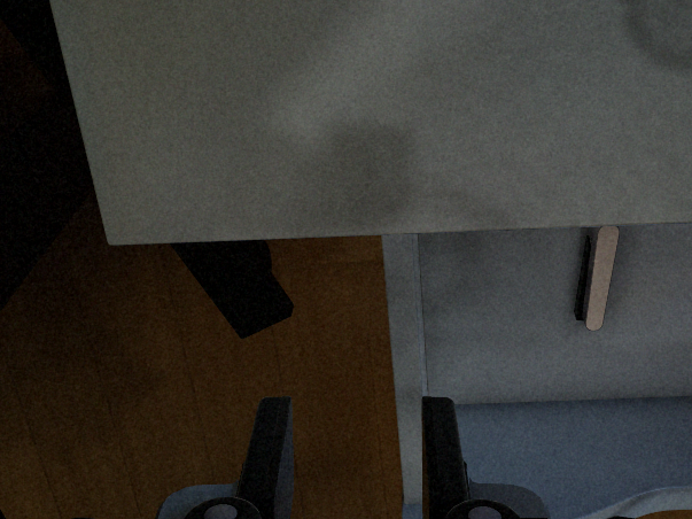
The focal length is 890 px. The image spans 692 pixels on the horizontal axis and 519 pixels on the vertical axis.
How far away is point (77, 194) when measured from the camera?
2.502 feet

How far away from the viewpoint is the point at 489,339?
0.473 m

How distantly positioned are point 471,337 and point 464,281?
0.035m

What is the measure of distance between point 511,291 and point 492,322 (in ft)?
0.069

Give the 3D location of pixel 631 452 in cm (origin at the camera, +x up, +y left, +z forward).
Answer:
(-9.9, -14.6, 45.1)

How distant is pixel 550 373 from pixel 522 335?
0.030m

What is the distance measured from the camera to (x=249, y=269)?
1.011m

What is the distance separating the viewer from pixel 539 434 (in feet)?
1.540

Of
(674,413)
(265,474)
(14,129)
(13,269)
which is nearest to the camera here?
(265,474)

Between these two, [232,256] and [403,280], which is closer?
[403,280]

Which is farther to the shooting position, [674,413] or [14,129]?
[14,129]

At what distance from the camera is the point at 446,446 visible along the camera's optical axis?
0.154 m

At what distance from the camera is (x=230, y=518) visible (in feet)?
0.430

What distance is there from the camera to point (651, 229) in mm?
434

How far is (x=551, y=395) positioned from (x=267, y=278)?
1.878 ft

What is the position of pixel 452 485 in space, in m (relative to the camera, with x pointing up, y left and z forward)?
(-0.036, -0.017, 0.143)

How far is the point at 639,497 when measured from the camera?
0.427 meters

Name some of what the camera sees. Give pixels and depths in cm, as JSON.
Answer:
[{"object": "folding knife", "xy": [593, 300], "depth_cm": 43.7}]
